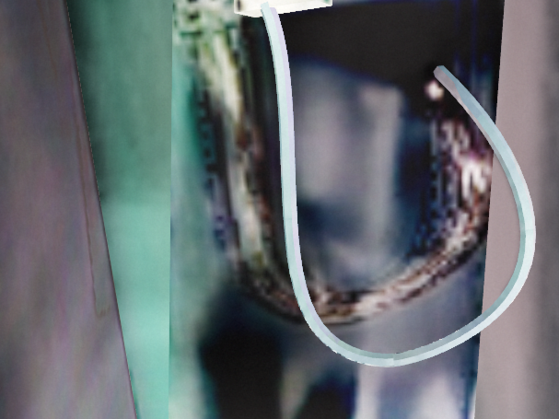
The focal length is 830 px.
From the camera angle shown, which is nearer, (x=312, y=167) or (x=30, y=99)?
(x=312, y=167)

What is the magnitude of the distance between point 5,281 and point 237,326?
45 mm

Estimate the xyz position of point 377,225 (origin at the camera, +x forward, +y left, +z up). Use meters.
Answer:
(0.146, -0.017, -0.003)

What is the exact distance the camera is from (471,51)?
0.134 meters

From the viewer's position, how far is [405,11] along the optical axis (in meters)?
0.132

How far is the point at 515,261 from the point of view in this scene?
0.162m

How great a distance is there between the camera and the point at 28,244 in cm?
17.3

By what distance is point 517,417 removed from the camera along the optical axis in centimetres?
16.7

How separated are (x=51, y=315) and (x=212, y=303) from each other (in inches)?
1.93

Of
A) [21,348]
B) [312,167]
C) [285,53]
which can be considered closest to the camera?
[285,53]

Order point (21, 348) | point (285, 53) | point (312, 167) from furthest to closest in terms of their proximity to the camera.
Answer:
1. point (21, 348)
2. point (312, 167)
3. point (285, 53)

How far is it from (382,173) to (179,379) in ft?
0.186

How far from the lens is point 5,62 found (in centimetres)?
16.7

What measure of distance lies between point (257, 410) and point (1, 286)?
5.4 cm

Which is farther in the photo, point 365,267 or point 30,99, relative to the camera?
point 30,99

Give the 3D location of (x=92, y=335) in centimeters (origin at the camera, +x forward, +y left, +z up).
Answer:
(21.4, 4.8, -3.2)

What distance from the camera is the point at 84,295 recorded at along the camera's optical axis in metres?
0.209

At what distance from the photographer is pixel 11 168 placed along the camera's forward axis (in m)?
0.166

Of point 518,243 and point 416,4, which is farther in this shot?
point 518,243

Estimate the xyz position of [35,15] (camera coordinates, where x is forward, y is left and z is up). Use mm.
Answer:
(185, 53, 43)

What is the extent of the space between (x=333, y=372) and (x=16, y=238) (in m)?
0.068

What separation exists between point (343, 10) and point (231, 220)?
4.1 cm

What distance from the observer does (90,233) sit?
0.712ft
